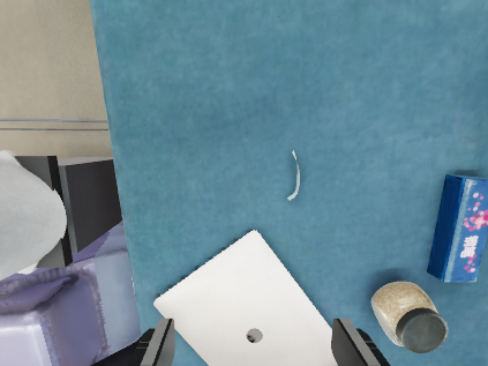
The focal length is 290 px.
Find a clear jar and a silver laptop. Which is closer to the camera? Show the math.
Clear jar: at (393, 298), depth ≈ 43.2 cm
Silver laptop: at (282, 322), depth ≈ 49.4 cm
Compare the depths: 43.2 < 49.4
Closer to the camera: clear jar
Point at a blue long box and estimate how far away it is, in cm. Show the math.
Pixel: (459, 192)
Edge pixels: (452, 281), (473, 176)
Apparent size = √((473 - 452)² + (281 - 176)²) = 107 px
True size ≈ 16.1 cm
Depth = focal length × true size / apparent size = 290 × 16.1 / 107 = 43.6 cm
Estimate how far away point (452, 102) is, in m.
0.420
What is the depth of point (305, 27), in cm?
39.5
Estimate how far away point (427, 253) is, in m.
0.478
